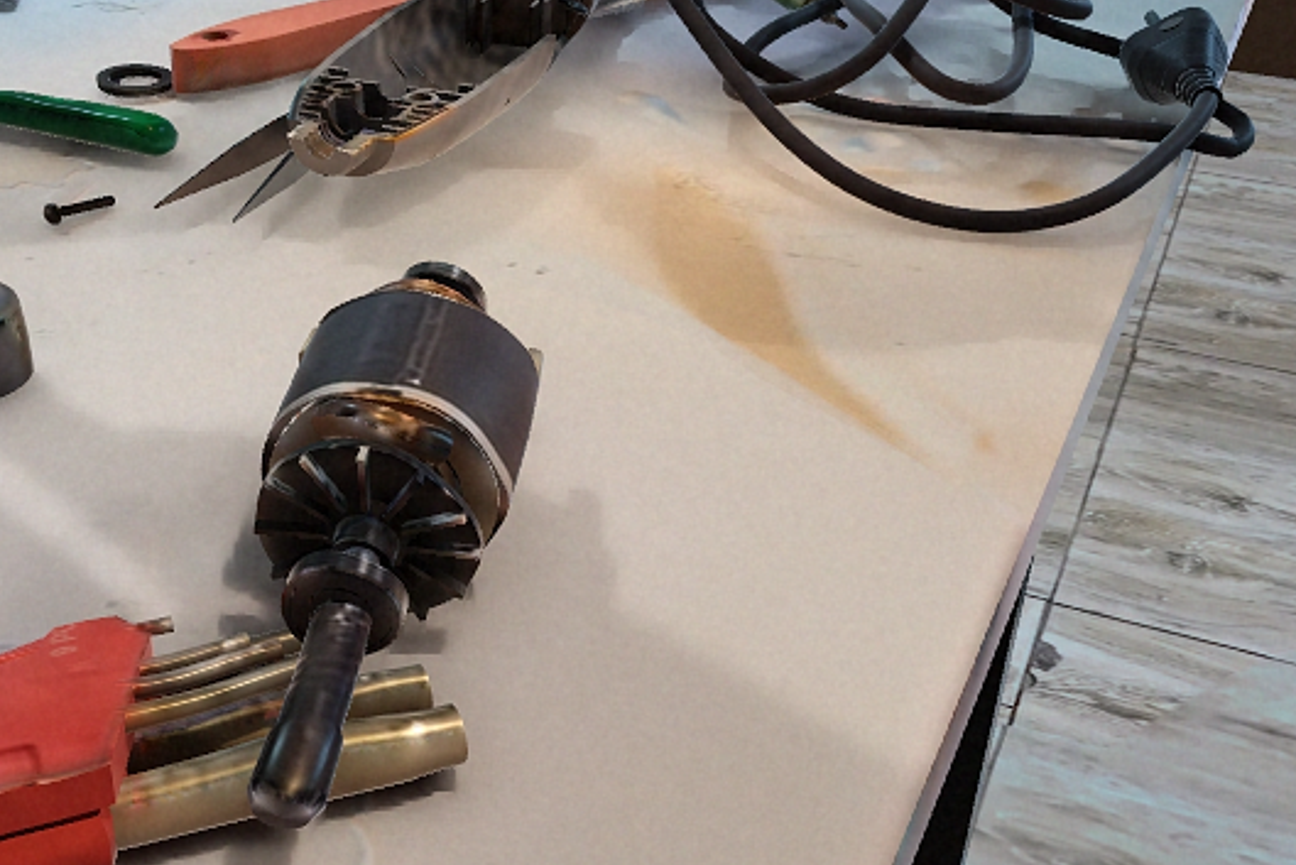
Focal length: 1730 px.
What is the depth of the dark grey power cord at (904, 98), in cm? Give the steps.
Physical size: about 12.7 cm
Endpoints: (727, 98), (1221, 98)
Size in pixels = 1221 - 727 = 494 px
Depth = focal length * physical size / size in pixels = 1730 * 12.7 / 494 = 44.5 cm
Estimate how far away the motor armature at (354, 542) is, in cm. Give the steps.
Physical size: about 3.5 cm
Endpoints: (257, 505), (467, 585)
Size in pixels = sqrt((467 - 257)^2 + (585 - 505)^2) = 225 px
Depth = focal length * physical size / size in pixels = 1730 * 3.5 / 225 = 26.9 cm
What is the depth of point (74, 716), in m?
0.228
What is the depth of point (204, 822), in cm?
23.0
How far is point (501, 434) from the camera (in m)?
0.272
